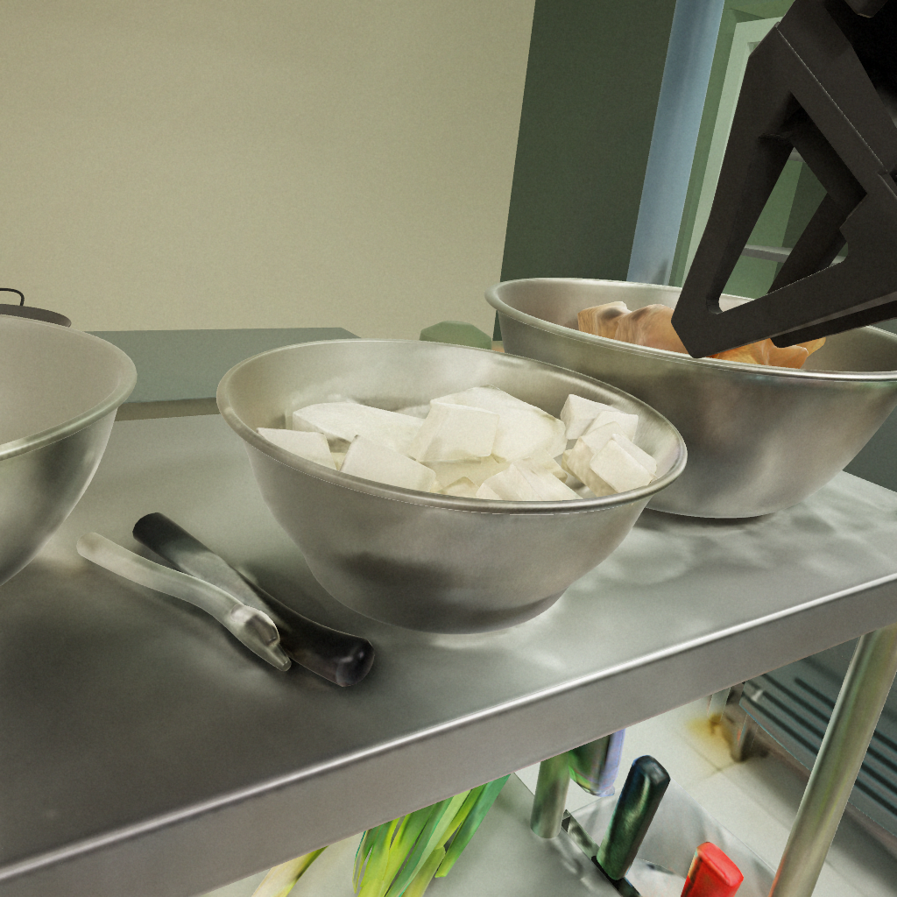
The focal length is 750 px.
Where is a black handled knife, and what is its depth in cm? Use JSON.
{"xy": [632, 807], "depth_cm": 68.7}
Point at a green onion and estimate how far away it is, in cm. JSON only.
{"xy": [375, 872], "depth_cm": 65.3}
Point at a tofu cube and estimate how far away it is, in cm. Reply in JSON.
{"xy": [470, 438], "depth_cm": 29.0}
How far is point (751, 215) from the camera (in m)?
0.192
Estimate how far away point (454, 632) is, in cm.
26.1
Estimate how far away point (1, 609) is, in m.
0.260
